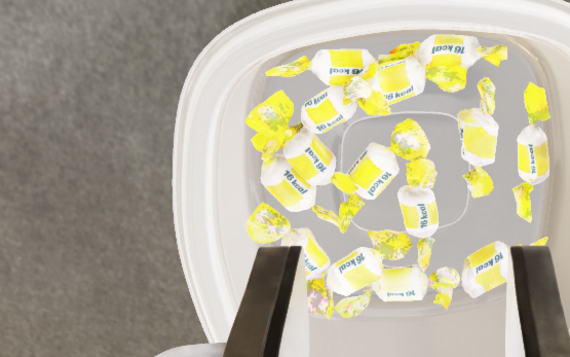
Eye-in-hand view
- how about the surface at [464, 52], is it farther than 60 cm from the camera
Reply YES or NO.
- NO.
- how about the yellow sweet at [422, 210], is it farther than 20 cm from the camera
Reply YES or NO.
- YES.
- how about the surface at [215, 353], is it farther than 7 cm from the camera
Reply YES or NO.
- YES.
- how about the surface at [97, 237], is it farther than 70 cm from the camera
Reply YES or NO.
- NO.
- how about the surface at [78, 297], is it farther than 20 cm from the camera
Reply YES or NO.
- YES.
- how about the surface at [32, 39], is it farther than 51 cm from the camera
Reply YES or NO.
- NO.
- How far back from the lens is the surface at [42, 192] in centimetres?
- 42.5 cm.
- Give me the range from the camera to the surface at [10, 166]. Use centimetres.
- 42.1 cm.
